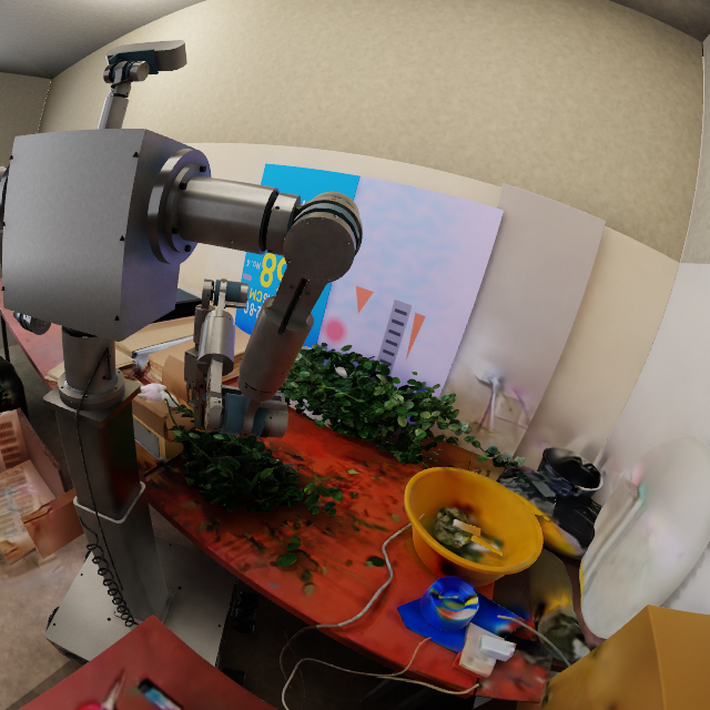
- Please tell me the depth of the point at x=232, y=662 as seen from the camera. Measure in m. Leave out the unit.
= 0.948
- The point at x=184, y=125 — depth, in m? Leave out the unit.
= 1.601
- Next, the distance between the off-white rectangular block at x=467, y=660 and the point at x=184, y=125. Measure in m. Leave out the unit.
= 2.544
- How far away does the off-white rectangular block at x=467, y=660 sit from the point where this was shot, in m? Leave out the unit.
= 0.495
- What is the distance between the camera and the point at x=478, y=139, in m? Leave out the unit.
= 1.107
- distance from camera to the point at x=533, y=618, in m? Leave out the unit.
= 0.624
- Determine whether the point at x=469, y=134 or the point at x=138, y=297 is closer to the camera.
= point at x=138, y=297
